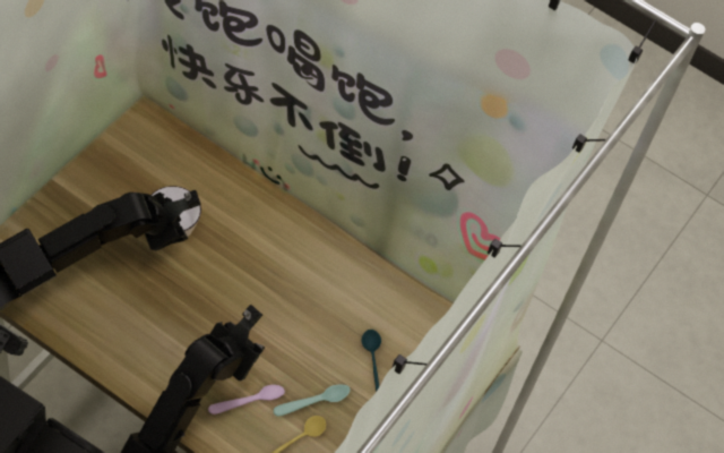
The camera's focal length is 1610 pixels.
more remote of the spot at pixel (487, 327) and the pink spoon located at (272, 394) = The pink spoon located at (272, 394).
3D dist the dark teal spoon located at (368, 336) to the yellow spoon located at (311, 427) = 0.23 meters.
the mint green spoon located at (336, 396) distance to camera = 3.19 meters.
